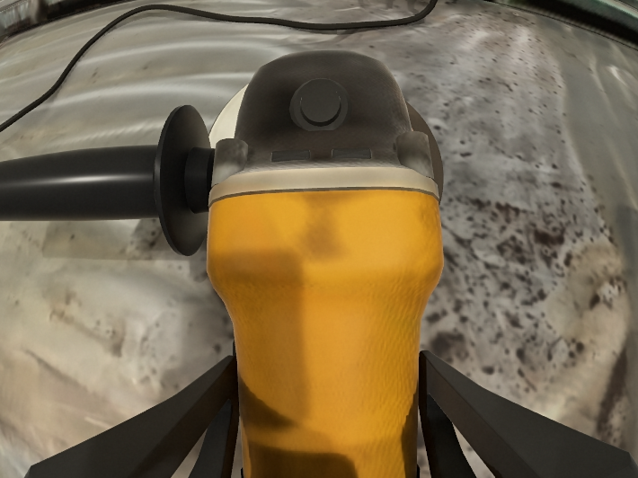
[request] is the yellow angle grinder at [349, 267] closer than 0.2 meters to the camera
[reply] yes
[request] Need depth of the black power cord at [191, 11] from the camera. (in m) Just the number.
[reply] 0.326
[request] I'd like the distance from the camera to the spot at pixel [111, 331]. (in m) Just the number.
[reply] 0.208
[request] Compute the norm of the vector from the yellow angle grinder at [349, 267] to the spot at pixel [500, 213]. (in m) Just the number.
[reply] 0.194
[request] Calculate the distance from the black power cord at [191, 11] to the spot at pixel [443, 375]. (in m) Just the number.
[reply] 0.415
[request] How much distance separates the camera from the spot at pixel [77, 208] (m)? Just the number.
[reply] 0.120
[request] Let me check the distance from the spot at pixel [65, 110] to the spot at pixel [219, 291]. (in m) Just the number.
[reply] 0.350
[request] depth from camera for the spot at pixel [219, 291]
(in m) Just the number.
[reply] 0.094
